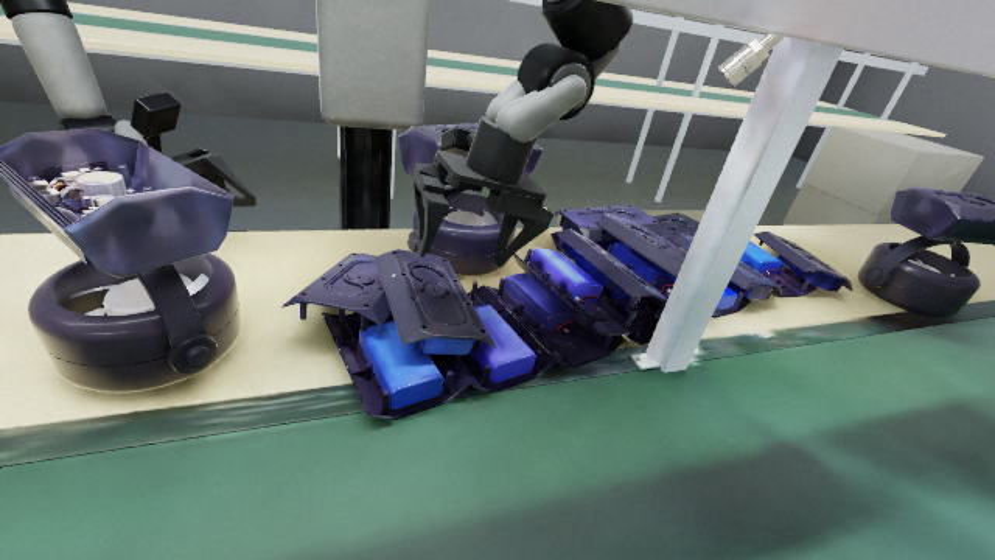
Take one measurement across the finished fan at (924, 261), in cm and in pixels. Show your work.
Actual size: about 21.1 cm
Edges: (908, 310), (949, 191)
Size in the image = sqrt((949 - 908)^2 + (310 - 191)^2) = 126 px
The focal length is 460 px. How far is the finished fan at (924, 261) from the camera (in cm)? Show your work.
Distance = focal length * actual size / size in the image = 460 * 21.1 / 126 = 77.0 cm
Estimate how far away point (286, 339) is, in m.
0.509
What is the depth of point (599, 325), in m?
0.561
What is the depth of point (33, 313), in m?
0.385
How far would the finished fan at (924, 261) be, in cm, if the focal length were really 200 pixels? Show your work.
Distance = focal length * actual size / size in the image = 200 * 21.1 / 126 = 33.5 cm
